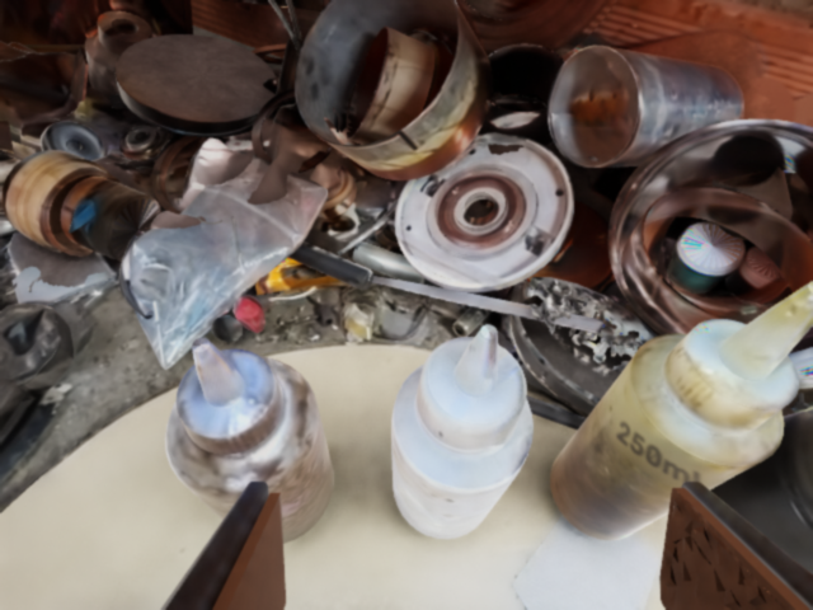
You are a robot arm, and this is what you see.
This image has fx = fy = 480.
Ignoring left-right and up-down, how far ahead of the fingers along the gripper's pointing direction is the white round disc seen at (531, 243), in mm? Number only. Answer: 187
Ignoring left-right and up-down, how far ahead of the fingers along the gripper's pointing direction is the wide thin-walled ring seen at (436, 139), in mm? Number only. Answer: 201
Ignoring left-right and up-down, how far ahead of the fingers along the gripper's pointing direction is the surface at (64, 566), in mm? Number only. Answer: 97
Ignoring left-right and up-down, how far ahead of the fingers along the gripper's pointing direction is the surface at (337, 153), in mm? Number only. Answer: 246
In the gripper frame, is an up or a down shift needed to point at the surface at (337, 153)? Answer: up
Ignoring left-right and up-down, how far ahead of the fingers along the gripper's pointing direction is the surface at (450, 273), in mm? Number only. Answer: 192
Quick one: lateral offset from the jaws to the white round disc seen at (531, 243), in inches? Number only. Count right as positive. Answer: +2
